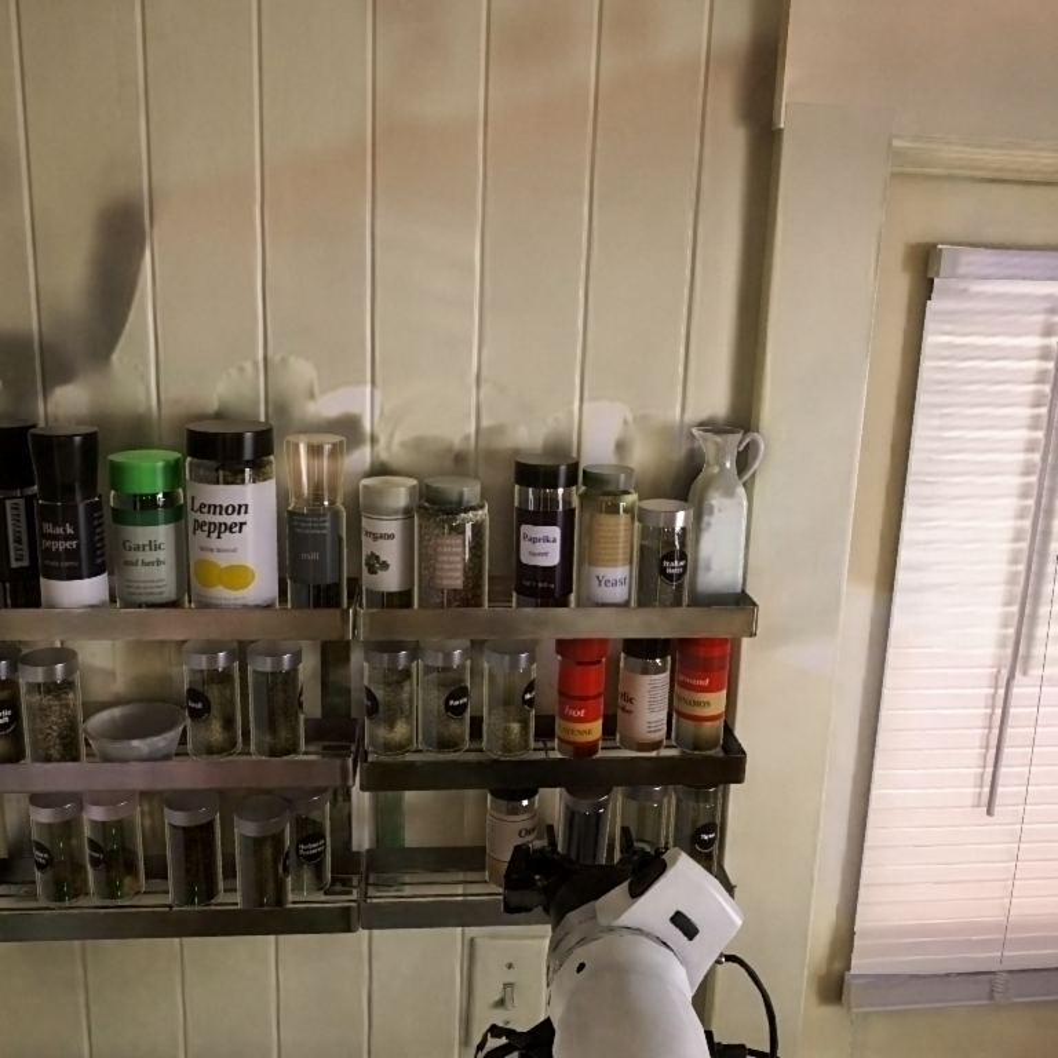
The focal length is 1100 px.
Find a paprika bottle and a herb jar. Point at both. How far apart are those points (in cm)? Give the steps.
Paprika bottle: at (544, 509), depth ≈ 83.6 cm
Herb jar: at (667, 533), depth ≈ 83.2 cm
Gap in the image plane ≈ 9.5 cm
Depth gap = 83.6 - 83.2 = 0.4 cm
Straight-line distance = √(gap in the image plane² + depth gap²) = √(9.5² + 0.4²) = 9.5 cm
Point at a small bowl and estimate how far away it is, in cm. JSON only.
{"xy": [139, 721], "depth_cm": 90.2}
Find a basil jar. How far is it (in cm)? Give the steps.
Position in the image: (216, 733)
Edges: (186, 701), (239, 699)
Size in pixels = √((239 - 186)² + (701 - 699)²) = 53 px
True size ≈ 4.1 cm
Depth = focal length × true size / size in pixels = 1100 × 4.1 / 53 = 85.1 cm
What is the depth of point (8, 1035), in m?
0.98
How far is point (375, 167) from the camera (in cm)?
83.3
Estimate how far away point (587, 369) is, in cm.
88.4
